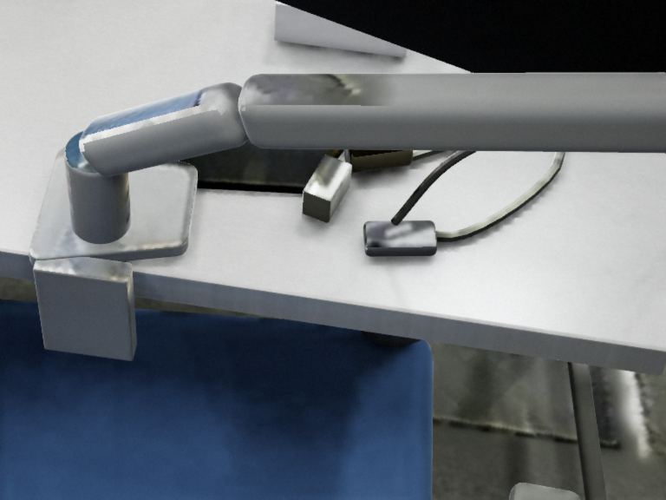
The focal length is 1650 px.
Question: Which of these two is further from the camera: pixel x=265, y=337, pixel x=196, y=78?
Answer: Pixel x=265, y=337.

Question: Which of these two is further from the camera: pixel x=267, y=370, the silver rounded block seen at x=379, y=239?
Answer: Pixel x=267, y=370.

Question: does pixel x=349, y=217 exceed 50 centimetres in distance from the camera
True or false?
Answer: True.

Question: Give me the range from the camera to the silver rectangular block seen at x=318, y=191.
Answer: 105.7 centimetres.

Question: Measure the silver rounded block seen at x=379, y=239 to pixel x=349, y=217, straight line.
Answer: 3.5 centimetres.

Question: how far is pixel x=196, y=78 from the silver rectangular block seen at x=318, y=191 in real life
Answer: 14.7 centimetres.

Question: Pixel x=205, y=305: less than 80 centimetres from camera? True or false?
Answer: False.

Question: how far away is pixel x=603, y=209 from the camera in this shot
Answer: 109.4 centimetres.

